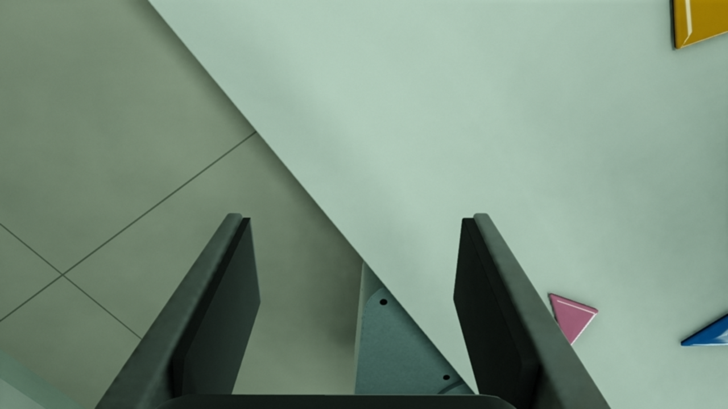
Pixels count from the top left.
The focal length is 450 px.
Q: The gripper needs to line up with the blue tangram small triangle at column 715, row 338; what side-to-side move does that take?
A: About 7.4 inches to the right.
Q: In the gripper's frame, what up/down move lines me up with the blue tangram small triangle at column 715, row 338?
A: The up/down offset of the blue tangram small triangle at column 715, row 338 from the tool axis, in gripper coordinates, is 3.9 inches down.
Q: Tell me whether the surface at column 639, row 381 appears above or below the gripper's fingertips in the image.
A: The surface at column 639, row 381 appears below the gripper's fingertips in the image.
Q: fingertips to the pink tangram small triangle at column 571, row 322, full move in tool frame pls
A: You'd move 4.3 inches to the right, 3.5 inches down and 2.8 inches forward.
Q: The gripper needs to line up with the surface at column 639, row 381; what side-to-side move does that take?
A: About 6.3 inches to the right.
